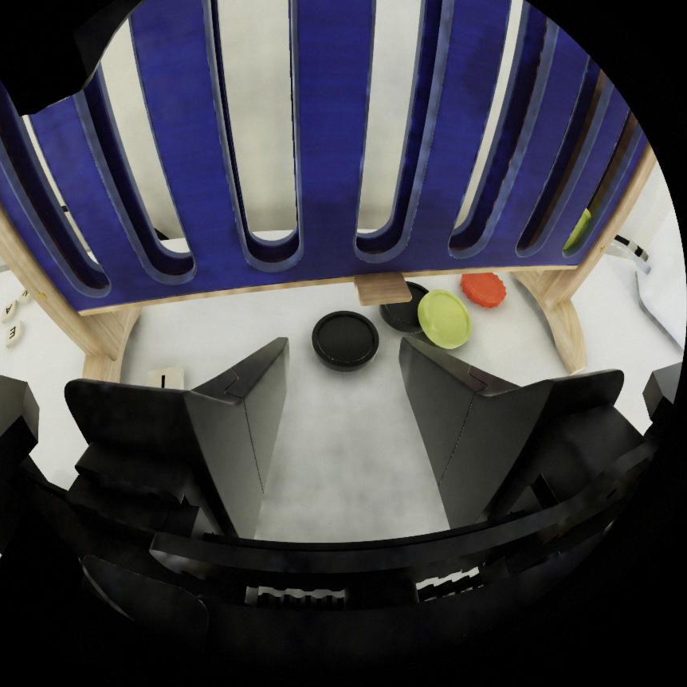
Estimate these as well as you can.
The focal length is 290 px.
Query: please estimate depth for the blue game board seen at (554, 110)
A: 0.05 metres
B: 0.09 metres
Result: A
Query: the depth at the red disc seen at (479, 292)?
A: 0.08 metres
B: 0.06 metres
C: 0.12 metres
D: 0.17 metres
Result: D
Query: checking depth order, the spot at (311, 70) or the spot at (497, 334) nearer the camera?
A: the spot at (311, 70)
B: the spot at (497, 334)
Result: A
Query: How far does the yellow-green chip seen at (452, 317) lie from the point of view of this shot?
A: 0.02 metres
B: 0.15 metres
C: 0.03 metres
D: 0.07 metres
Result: B
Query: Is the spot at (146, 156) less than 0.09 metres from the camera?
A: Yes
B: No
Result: B
